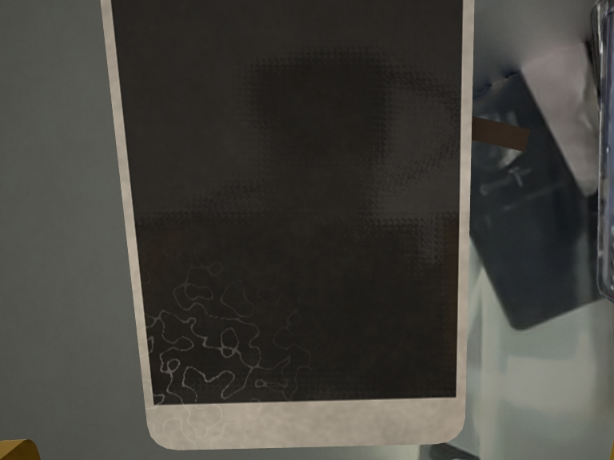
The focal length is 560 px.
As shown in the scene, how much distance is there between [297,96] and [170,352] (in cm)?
6.3

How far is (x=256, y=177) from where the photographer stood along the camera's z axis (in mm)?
116

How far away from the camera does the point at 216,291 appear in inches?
4.78

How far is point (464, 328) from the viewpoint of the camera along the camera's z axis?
12.2cm

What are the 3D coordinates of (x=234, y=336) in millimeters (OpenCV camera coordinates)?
(-16, 24, 123)

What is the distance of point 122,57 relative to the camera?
11.1cm

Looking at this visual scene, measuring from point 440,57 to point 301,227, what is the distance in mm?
44

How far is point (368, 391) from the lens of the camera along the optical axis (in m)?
0.126

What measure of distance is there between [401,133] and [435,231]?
0.022m

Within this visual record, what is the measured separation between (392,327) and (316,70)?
57 millimetres

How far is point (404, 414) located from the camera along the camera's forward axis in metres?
0.127

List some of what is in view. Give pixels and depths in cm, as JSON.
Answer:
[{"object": "white phone", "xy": [285, 303], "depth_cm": 12.2}]

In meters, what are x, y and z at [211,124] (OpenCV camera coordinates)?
(-0.020, -0.022, 0.114)

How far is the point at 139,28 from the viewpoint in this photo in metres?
0.110

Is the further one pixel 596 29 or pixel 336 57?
pixel 596 29

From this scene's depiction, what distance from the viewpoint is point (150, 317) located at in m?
0.123

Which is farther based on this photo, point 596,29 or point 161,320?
point 596,29
